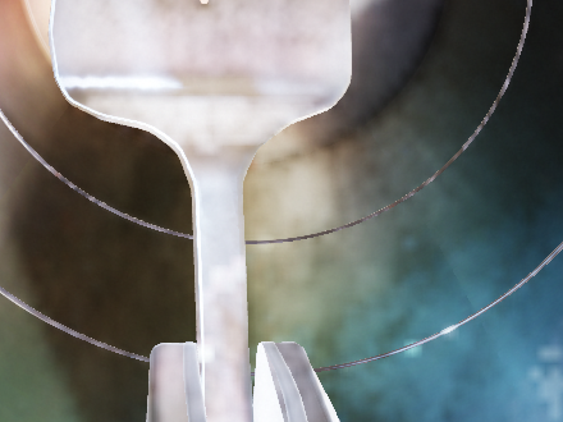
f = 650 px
<question>How far away does the metal serving utensil at [300, 42] sit from the point where this was shot?
Options: 36 mm | 130 mm | 68 mm | 19 mm</question>
<answer>130 mm</answer>
<question>Which sits in front relative to the camera, point [204, 90] or point [137, 384]?
Options: point [204, 90] | point [137, 384]</question>
<answer>point [204, 90]</answer>
<question>From this vantage point, how far off is point [462, 347]?
Options: 121 mm | 359 mm | 250 mm | 174 mm</question>
<answer>174 mm</answer>
<question>Is point [215, 19] further back in the scene than point [24, 50]?
Options: No | Yes</question>
<answer>No</answer>
<question>camera to point [182, 319] distance pls
Options: 33 mm | 192 mm | 59 mm | 106 mm</question>
<answer>192 mm</answer>
<question>Estimate how far from the lens point [223, 406] is.
Options: 98 mm | 60 mm</question>
<answer>98 mm</answer>
